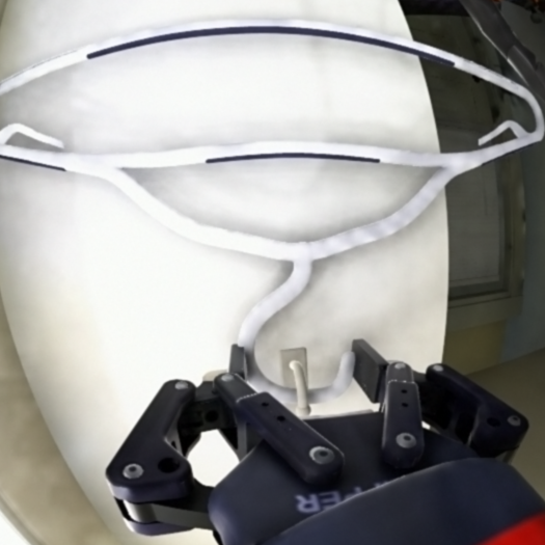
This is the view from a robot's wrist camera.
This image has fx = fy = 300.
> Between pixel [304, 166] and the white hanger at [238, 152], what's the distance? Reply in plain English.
Looks like 4.5 cm.
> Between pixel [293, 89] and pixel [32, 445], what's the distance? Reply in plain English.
Looks like 31.3 cm.
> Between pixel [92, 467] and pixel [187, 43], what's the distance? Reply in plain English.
Looks like 33.3 cm.
